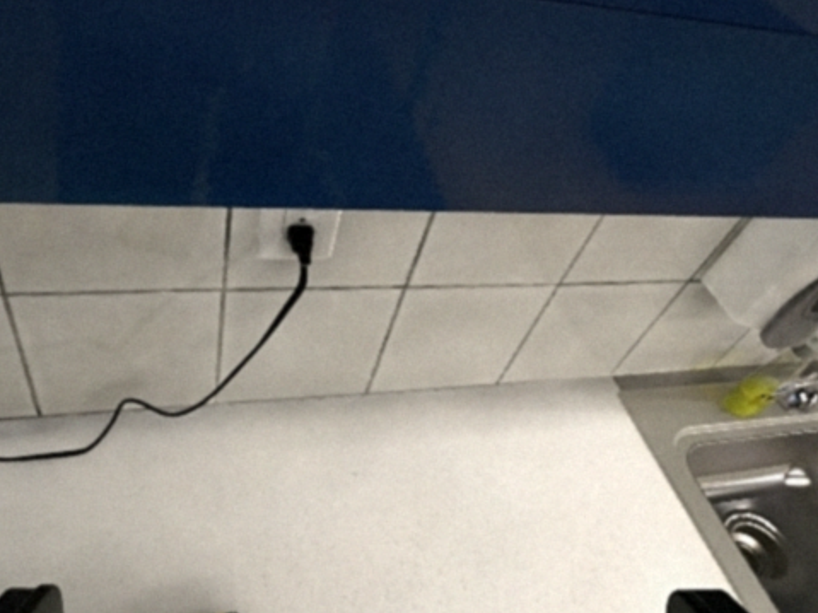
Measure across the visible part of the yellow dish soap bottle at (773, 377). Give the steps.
Actual span ~ 12.6 cm
Opposite edges: (729, 411), (800, 358)
Span in the image = sqrt((800 - 729)**2 + (411 - 358)**2) = 89 px
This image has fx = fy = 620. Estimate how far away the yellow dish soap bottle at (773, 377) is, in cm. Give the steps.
Depth = focal length * actual span / span in the image = 620 * 12.6 / 89 = 87.8 cm
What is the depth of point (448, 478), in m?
0.79
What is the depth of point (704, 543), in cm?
80.4
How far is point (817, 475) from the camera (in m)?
1.05
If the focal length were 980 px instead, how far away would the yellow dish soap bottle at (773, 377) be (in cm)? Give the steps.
Depth = focal length * actual span / span in the image = 980 * 12.6 / 89 = 138.7 cm
